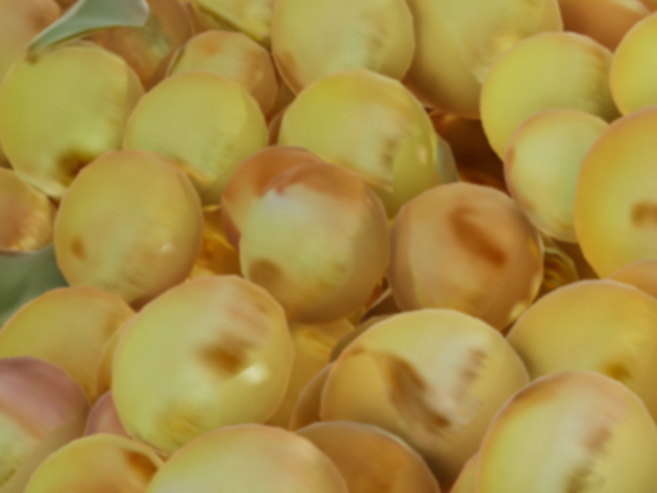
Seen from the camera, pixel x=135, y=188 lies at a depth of 73.5cm.
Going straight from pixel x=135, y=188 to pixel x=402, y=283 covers 6.0cm.
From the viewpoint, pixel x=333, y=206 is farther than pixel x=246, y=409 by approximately 10.5cm.
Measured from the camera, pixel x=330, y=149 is 76.1cm away.
